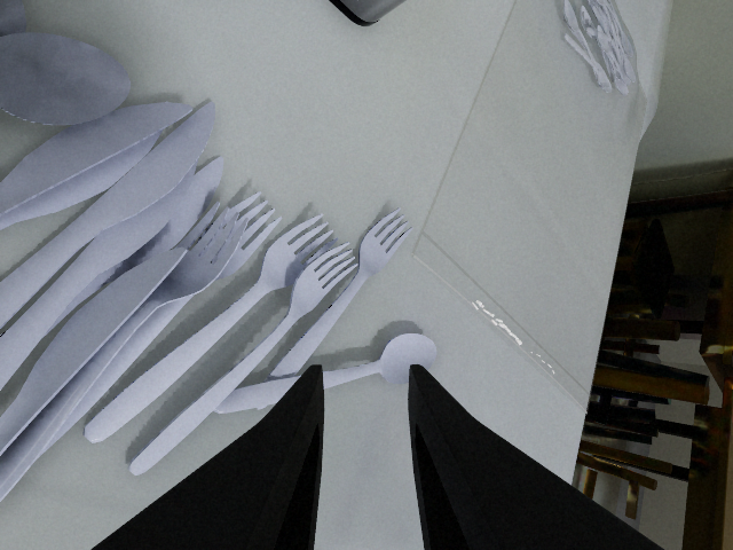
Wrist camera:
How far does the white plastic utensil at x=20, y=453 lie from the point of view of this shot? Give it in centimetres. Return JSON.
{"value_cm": 15.1}
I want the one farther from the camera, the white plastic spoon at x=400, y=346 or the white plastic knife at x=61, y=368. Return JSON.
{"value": "white plastic spoon"}
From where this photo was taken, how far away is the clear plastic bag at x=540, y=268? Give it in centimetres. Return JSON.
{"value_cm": 40.4}
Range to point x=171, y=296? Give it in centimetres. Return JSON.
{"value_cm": 18.1}
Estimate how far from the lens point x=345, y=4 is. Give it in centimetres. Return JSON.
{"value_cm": 25.4}
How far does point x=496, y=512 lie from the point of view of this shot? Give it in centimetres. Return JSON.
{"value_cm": 5.3}
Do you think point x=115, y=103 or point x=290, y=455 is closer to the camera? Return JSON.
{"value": "point x=290, y=455"}
